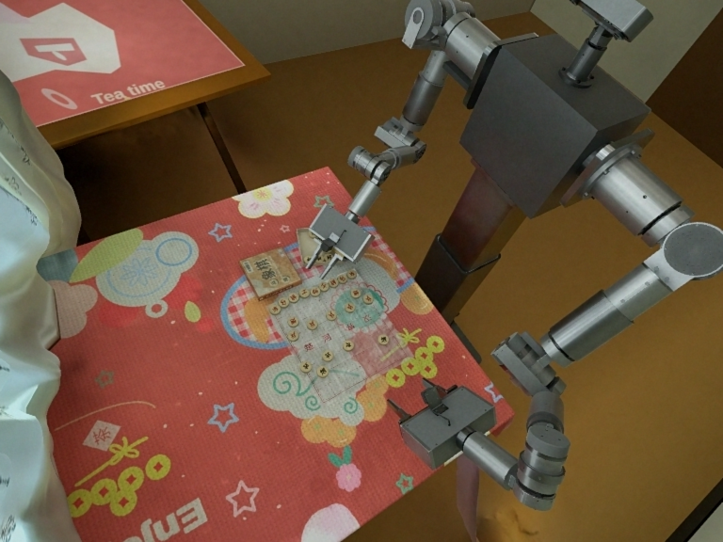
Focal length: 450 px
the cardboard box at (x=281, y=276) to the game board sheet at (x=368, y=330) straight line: 10.6 inches.
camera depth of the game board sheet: 45.5 inches.
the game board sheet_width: 10.6 inches.
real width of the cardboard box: 4.9 inches.
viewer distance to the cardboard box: 46.5 inches.
